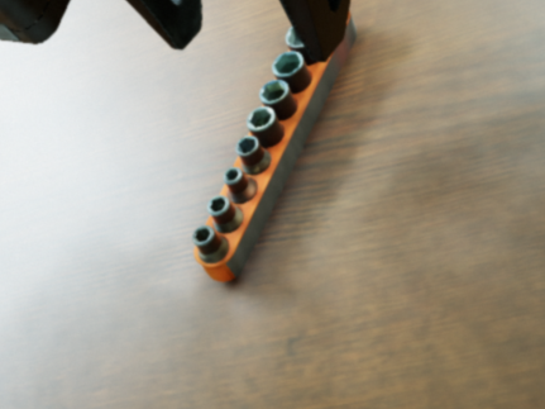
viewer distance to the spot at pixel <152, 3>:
28.7 cm
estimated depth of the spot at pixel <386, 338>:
29.1 cm
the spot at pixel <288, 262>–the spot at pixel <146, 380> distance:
6.6 cm
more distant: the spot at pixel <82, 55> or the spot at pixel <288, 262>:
the spot at pixel <82, 55>
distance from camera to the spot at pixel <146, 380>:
31.0 cm
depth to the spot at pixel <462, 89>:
33.5 cm
